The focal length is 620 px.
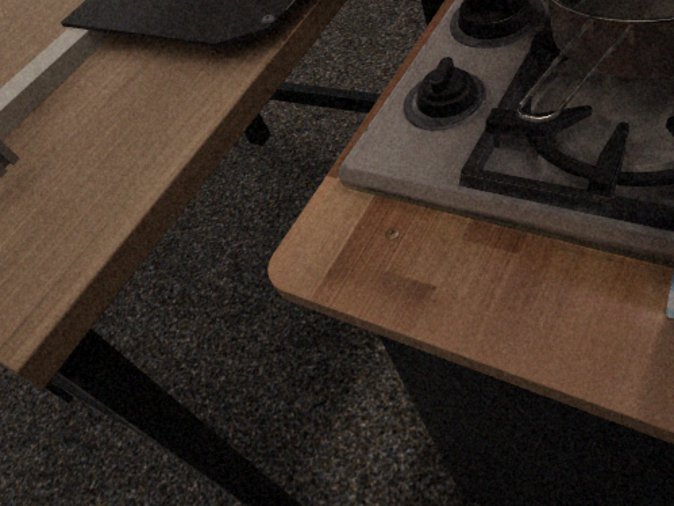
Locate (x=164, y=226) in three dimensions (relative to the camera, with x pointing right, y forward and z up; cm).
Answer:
(-11.8, 42.6, 1.8)

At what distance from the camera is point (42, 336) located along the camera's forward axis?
370 mm

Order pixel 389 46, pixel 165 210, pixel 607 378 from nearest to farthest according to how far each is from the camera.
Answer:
pixel 607 378 → pixel 165 210 → pixel 389 46

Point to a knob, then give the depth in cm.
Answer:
[484, 10], 38.4 cm

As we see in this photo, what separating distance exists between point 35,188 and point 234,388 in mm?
544

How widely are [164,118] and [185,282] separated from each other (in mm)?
668

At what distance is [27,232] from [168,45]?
206 mm

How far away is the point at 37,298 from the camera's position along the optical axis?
0.392 meters

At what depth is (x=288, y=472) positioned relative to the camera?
0.839m

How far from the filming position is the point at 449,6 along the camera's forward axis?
1.441ft

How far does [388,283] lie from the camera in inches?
12.41

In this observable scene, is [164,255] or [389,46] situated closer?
[164,255]

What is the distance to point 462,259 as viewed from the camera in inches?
12.21

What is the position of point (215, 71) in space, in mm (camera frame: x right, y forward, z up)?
(-96, 488, 144)

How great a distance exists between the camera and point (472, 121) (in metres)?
0.348

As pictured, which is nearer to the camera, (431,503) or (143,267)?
(431,503)

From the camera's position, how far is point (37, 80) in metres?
0.534

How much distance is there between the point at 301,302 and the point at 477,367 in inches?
3.92
